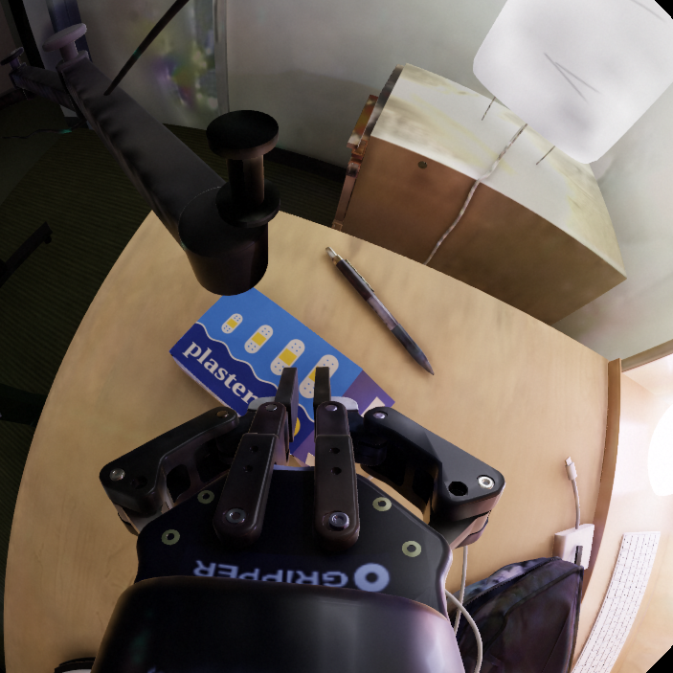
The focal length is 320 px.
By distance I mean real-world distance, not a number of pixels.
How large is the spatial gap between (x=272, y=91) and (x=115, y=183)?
83.5 centimetres

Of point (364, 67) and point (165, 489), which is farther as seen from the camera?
point (364, 67)

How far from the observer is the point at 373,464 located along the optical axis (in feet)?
0.395

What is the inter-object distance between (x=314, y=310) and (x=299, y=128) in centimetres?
118.0

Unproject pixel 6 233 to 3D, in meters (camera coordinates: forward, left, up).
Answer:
(0.941, 1.654, 0.516)

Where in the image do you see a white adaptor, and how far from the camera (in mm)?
(568,545), 211 mm

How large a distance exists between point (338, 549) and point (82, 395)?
24.3cm

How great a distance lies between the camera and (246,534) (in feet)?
0.208

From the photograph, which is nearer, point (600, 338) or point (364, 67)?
point (600, 338)

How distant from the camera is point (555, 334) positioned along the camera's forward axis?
0.992 ft

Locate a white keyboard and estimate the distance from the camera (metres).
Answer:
(626, 539), 0.209 metres

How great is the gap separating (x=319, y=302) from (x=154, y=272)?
14.7cm

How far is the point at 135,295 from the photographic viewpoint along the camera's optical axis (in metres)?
0.234

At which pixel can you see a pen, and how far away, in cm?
[342, 262], 26.8 cm

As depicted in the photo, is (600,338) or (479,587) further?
(600,338)

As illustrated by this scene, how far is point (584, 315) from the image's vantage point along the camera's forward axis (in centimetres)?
69.0

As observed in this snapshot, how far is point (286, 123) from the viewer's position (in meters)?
1.094

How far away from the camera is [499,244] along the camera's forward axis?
20.45 inches

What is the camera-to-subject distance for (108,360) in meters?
0.213

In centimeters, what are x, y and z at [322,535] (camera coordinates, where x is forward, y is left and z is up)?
(6.5, 0.3, -4.6)
